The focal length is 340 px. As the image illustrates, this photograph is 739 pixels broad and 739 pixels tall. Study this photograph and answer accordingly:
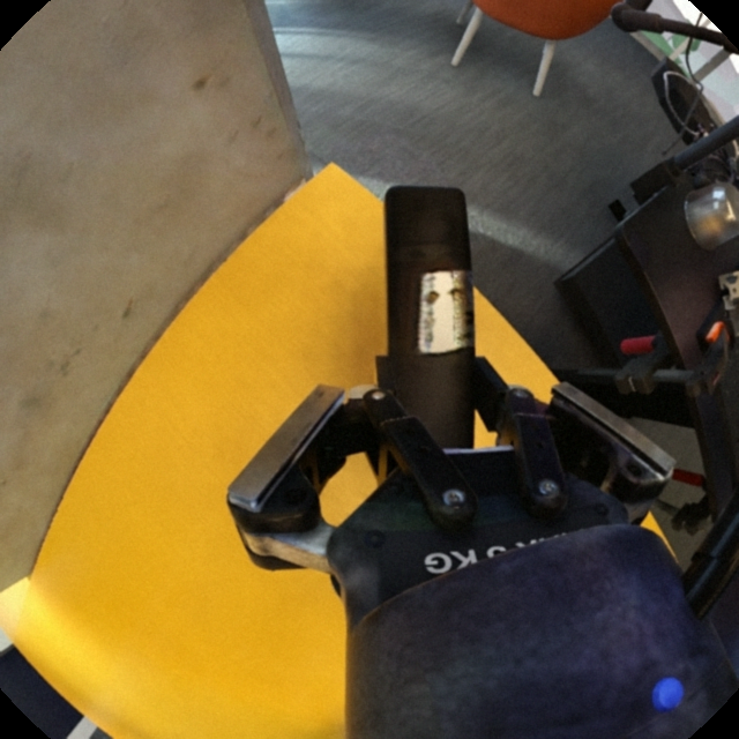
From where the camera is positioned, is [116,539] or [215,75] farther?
[116,539]

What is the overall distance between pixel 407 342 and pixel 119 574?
42.8 centimetres

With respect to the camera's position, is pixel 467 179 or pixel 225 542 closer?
pixel 225 542

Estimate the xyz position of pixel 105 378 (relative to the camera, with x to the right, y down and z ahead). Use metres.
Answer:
(-0.239, 0.008, 0.239)

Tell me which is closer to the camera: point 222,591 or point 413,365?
point 413,365

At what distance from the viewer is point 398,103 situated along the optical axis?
99.4cm

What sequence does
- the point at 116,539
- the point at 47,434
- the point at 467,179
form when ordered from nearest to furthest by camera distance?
the point at 47,434 → the point at 116,539 → the point at 467,179

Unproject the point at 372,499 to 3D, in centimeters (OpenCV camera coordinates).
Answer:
(0.1, 3.3, 8.1)

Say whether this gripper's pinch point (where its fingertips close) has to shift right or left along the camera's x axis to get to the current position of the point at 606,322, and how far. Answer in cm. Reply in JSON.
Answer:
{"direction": "right", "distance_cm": 71.8}

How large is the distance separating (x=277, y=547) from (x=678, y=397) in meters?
0.544

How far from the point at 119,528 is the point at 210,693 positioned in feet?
0.927

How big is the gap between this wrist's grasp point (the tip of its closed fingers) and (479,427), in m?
0.127

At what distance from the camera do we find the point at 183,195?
174mm

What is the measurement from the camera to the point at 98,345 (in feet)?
0.669

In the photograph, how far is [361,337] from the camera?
27.0cm

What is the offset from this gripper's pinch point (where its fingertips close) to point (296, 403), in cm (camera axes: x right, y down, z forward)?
(-9.1, 2.7, 10.0)

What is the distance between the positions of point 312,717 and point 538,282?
4.053ft

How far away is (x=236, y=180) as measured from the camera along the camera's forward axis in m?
0.204

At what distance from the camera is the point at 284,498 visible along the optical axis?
0.077 m

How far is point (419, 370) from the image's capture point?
6.11 inches

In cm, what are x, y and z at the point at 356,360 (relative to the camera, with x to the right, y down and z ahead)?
(-1.1, -0.7, 27.0)

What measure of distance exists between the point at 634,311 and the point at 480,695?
1.240 meters

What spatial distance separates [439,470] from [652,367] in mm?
357

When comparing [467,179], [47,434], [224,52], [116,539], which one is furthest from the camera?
[467,179]

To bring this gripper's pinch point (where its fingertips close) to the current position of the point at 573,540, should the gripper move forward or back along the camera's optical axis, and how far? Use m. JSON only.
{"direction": "back", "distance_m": 0.133}

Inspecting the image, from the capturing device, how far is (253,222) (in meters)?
0.268

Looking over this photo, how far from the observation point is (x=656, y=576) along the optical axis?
0.029 meters
